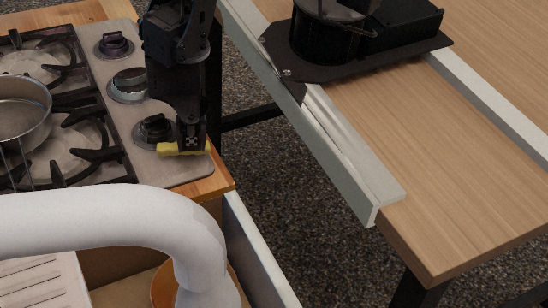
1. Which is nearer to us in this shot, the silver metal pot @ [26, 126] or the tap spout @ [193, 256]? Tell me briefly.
The tap spout, by the look of it.
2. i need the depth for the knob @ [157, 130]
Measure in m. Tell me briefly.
Close to 0.556 metres.
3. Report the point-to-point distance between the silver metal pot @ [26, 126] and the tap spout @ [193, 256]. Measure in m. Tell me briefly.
Roughly 0.372 metres.
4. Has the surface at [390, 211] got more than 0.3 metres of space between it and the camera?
yes
